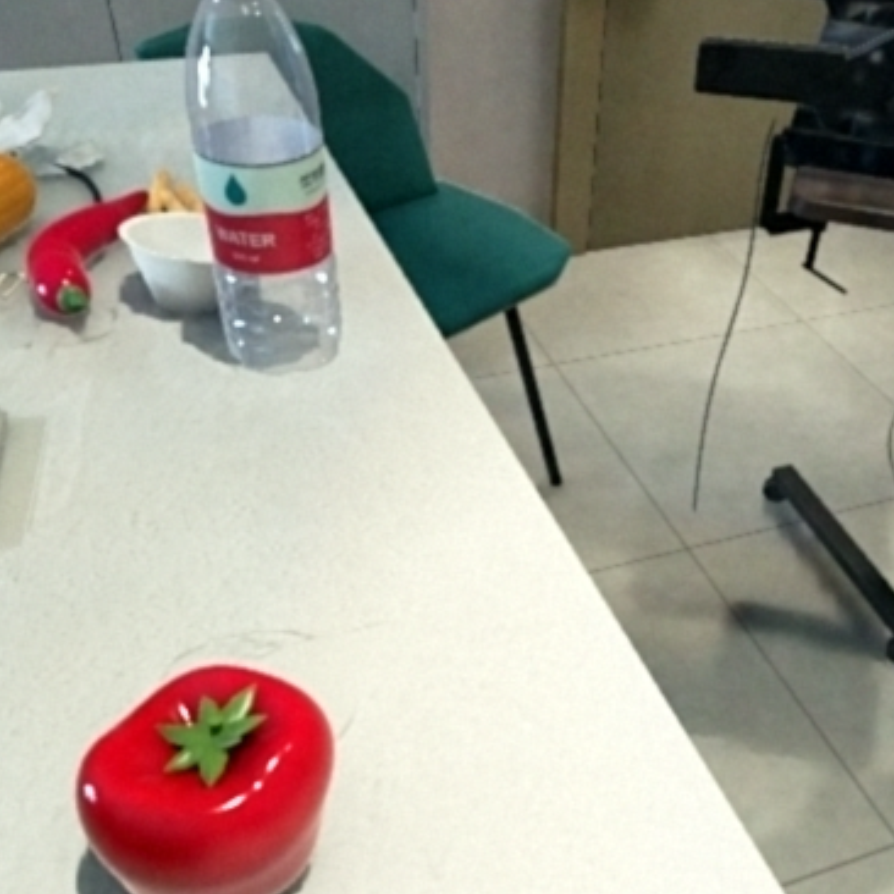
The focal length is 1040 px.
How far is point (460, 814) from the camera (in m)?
0.369
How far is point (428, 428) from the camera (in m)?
0.539
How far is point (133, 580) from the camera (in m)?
0.448
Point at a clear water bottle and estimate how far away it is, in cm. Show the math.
Pixel: (287, 238)
Edge pixels: (200, 184), (324, 166)
Apparent size = sqrt((324 - 200)^2 + (184 - 166)^2) = 125 px
True size ≈ 6.0 cm
Distance from the camera = focal length * true size / apparent size = 1040 * 6.0 / 125 = 49.9 cm
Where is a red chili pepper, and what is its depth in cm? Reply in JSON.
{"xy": [47, 260], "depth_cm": 58.9}
